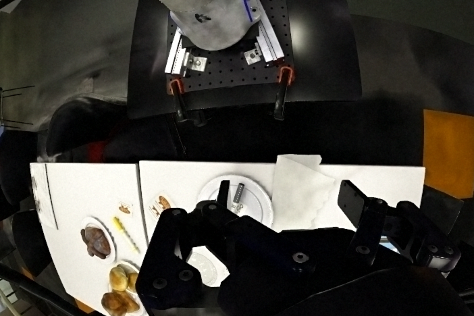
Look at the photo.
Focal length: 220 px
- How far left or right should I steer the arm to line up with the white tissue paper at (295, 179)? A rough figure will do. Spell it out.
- right eight centimetres
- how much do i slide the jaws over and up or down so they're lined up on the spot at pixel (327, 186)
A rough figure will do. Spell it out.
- right sixteen centimetres and down thirteen centimetres
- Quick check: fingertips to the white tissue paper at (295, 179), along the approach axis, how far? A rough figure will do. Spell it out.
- twenty-eight centimetres
